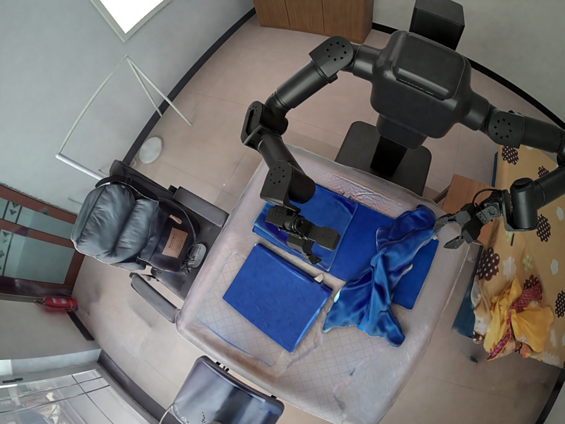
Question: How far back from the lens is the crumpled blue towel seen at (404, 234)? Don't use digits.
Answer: eighty-two centimetres

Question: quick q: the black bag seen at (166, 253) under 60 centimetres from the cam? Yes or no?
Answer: no

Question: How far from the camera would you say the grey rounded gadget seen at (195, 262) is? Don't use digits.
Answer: one hundred twenty-two centimetres

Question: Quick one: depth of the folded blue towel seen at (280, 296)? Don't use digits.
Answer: eighty-seven centimetres

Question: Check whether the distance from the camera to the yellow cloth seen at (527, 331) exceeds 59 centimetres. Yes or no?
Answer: yes

